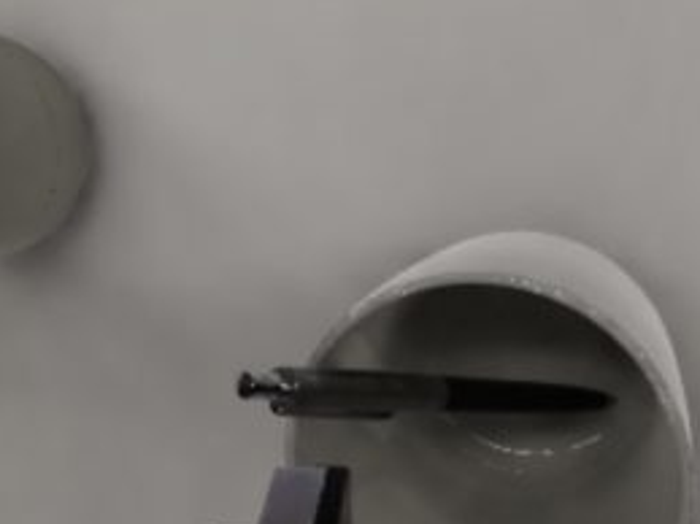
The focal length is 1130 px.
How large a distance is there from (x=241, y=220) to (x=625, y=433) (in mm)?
134

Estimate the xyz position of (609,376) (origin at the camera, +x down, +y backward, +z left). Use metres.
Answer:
(0.034, -0.328, -0.076)

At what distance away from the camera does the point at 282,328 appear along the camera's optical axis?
0.363m

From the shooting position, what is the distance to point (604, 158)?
326mm

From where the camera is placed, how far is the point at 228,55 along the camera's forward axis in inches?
13.80

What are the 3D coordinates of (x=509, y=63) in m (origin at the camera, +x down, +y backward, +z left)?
(-0.059, -0.328, -0.047)

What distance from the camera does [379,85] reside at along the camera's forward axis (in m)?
0.340

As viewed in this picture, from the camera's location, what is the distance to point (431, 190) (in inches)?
13.46

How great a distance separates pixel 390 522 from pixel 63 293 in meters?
0.145

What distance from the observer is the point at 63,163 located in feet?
1.134

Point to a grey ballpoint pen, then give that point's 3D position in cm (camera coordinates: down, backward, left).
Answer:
[287, 393], at (2.7, -24.1, 1.3)

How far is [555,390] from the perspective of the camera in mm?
304

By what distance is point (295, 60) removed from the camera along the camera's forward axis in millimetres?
345
